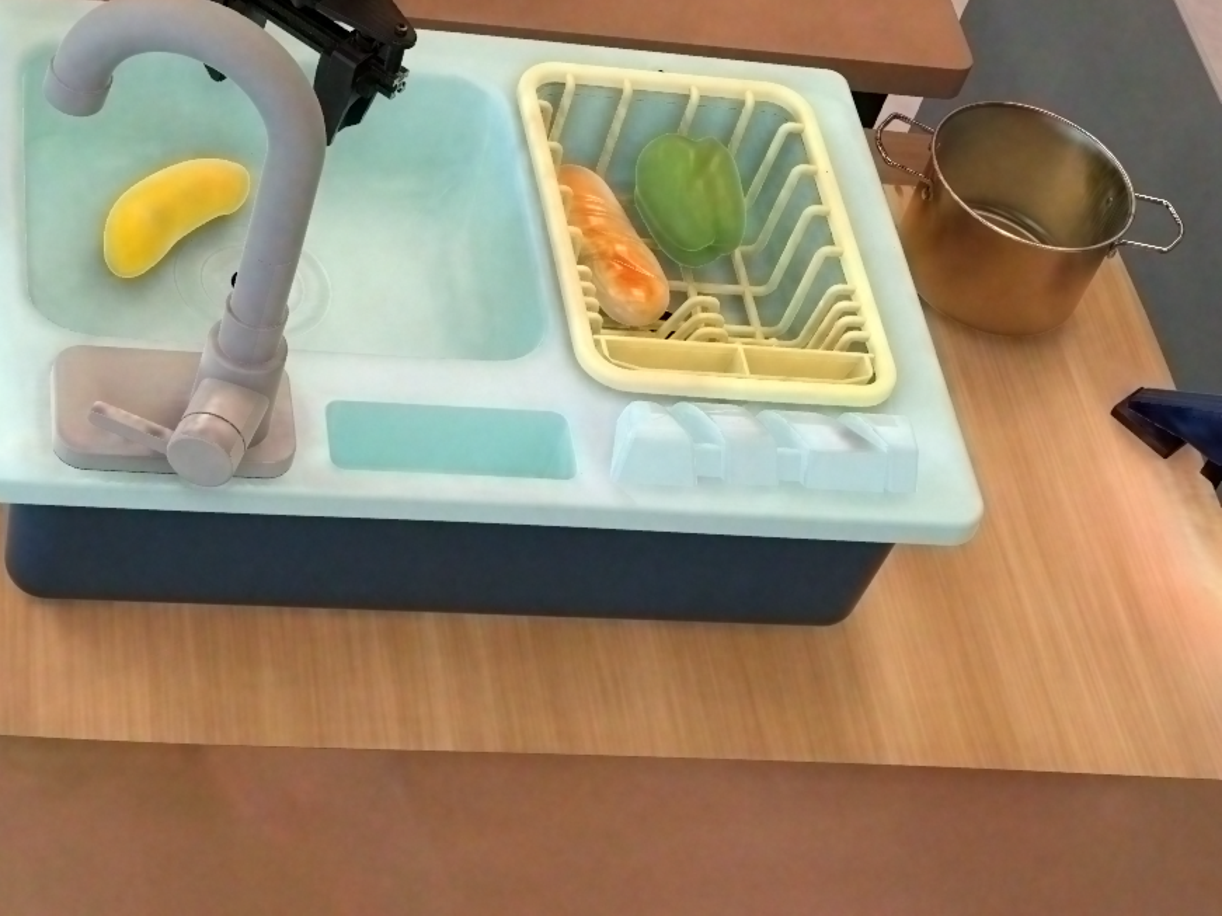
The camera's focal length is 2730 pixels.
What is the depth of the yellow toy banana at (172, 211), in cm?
110.8
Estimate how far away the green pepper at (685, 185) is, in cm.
115.3
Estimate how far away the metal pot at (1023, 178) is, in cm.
128.1
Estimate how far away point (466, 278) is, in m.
1.141
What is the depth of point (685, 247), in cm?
115.1
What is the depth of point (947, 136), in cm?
125.8
